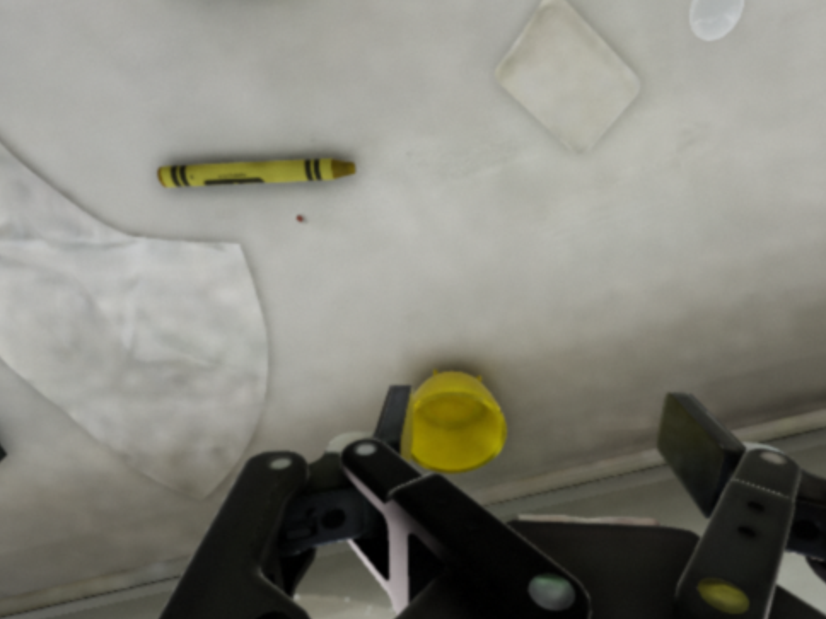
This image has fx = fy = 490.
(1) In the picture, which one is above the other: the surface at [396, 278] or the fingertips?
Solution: the surface at [396, 278]
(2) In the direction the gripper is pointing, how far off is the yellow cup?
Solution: 0.112 m
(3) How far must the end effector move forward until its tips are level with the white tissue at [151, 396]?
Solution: 0.107 m
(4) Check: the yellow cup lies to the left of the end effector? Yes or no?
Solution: yes
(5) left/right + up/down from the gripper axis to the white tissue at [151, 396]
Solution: 0.207 m left and 0.050 m down
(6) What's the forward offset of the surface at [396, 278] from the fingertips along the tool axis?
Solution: 0.103 m
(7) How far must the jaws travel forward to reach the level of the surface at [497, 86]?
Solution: 0.088 m
